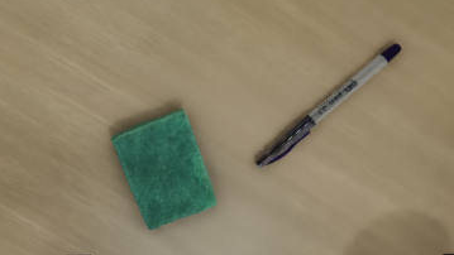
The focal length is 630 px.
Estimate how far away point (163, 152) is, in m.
0.493
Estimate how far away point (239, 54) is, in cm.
49.7
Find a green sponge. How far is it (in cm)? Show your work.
Location: (166, 182)
Edge pixels: (146, 121), (183, 216)
Size in the image = sqrt((183 - 146)**2 + (216 - 121)**2) = 102 px
True size ~ 8.3 cm
Depth = focal length * true size / size in the image = 630 * 8.3 / 102 = 51.3 cm
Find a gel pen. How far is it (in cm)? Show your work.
Location: (387, 58)
Edge pixels: (312, 119), (399, 45)
Size in the image = sqrt((399 - 312)**2 + (119 - 45)**2) = 114 px
True size ~ 8.9 cm
Depth = focal length * true size / size in the image = 630 * 8.9 / 114 = 49.2 cm
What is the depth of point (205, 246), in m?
0.531
